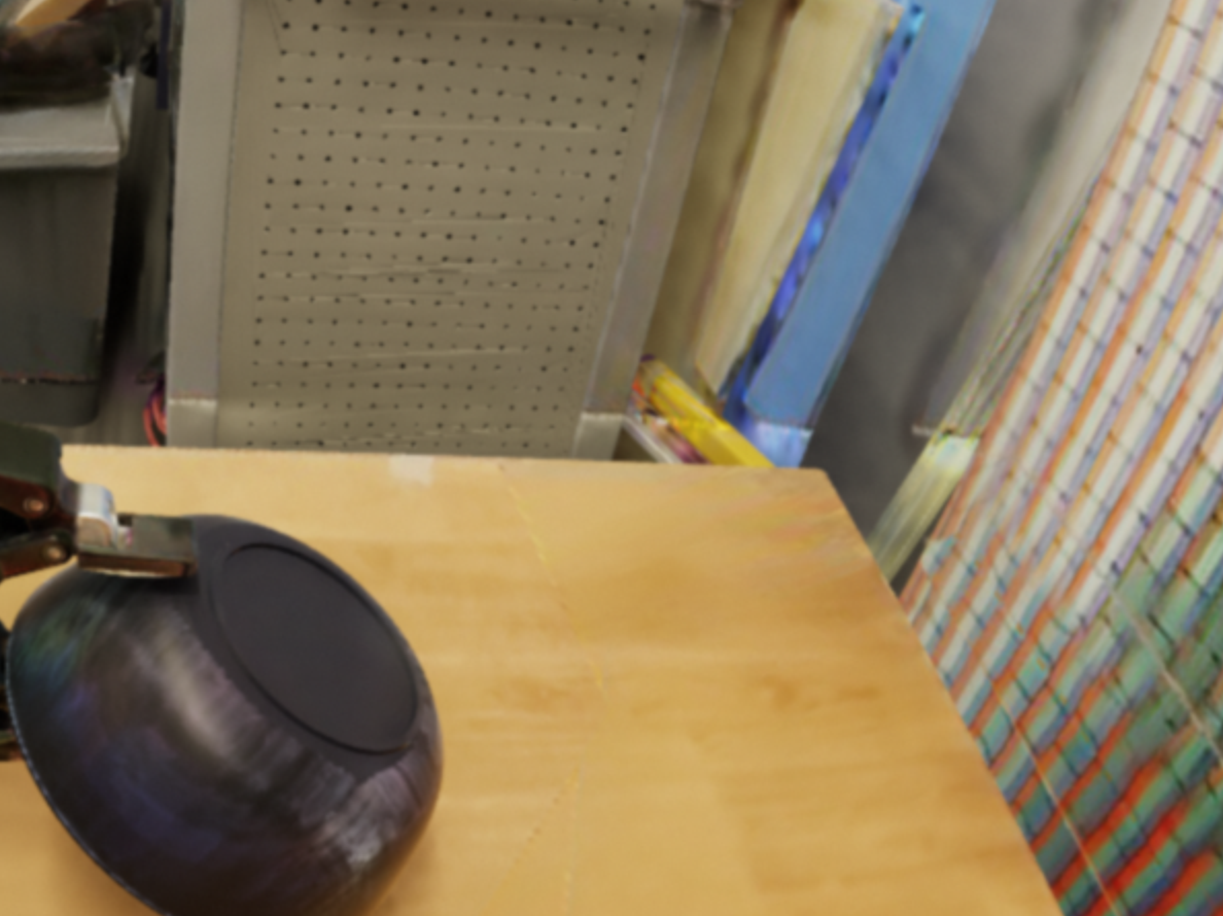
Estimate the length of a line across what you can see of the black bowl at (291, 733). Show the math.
Actual size ≈ 15.1 cm
Opposite edges: (70, 566), (390, 886)
Apparent size = √((390 - 70)² + (886 - 566)²) = 453 px
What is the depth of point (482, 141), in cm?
112.8
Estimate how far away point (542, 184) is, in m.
1.171
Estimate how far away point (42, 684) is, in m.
0.371
